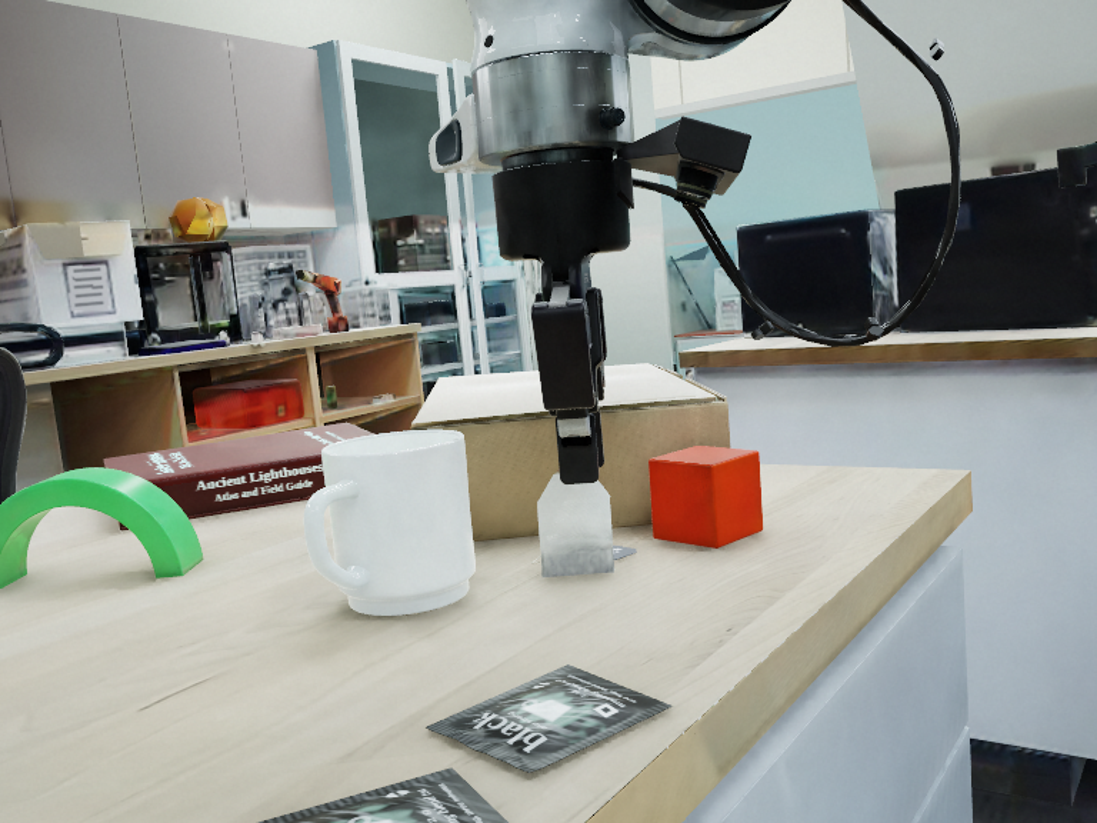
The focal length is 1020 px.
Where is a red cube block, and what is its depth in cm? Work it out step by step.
Location: (722, 499)
Edges: (651, 500), (761, 494)
Size in pixels = sqrt((761 - 651)**2 + (500 - 494)**2) = 110 px
Physical size ~ 6.9 cm
Distance from the camera = focal length * physical size / size in pixels = 1020 * 6.9 / 110 = 64.0 cm
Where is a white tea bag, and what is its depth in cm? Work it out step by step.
Location: (572, 527)
Edges: (538, 526), (611, 521)
Size in pixels = sqrt((611 - 538)**2 + (526 - 521)**2) = 73 px
Physical size ~ 4.2 cm
Distance from the camera = focal length * physical size / size in pixels = 1020 * 4.2 / 73 = 58.7 cm
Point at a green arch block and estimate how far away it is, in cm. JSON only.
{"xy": [177, 550], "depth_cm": 66.9}
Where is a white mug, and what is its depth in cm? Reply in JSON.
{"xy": [420, 542], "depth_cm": 53.3}
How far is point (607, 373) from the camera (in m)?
0.922
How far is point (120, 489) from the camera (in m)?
0.664
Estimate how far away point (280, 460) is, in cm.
87.8
